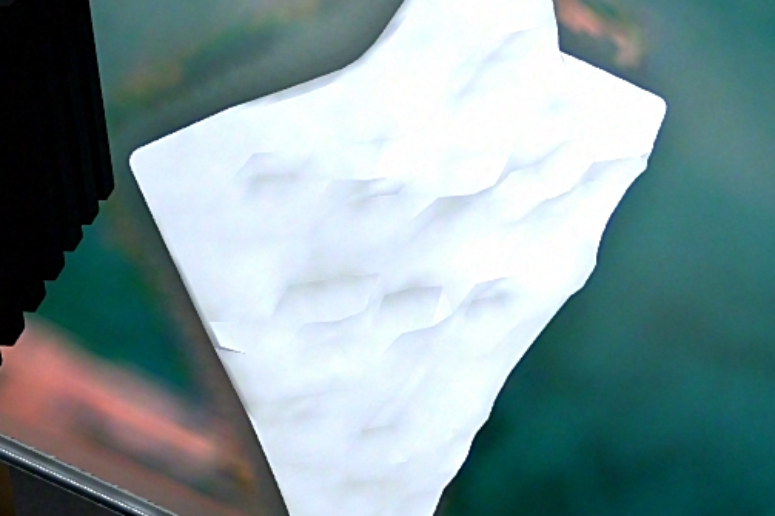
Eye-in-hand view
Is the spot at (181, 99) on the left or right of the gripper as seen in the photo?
My answer: left.

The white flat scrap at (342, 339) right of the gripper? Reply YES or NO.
NO

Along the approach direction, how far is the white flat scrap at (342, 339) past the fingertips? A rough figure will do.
That'd be 9 cm.

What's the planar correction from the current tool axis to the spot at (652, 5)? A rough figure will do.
The in-plane displacement from the gripper axis to the spot at (652, 5) amounts to 2 cm to the right and 4 cm down.

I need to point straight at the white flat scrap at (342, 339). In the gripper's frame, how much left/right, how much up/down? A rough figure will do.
It's 4 cm to the left and 9 cm down.

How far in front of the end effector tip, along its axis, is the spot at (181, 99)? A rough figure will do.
10 cm forward.

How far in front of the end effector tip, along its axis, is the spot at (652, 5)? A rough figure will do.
The spot at (652, 5): 14 cm.

